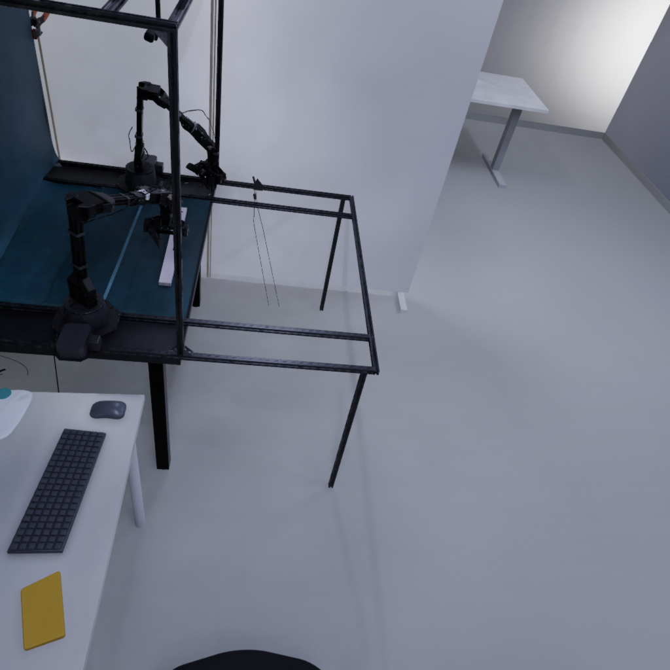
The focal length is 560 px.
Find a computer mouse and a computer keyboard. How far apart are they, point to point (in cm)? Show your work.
Computer mouse: at (101, 412), depth ≈ 166.0 cm
Computer keyboard: at (43, 532), depth ≈ 138.4 cm
Difference across the image ≈ 25.9 cm
Depth difference = 166.0 - 138.4 = 27.6 cm
Total distance = sqrt(difference across the image^2 + depth difference^2) = sqrt(25.9^2 + 27.6^2) = 37.8 cm
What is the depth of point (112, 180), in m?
2.595
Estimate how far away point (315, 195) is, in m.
2.794
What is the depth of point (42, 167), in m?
2.463
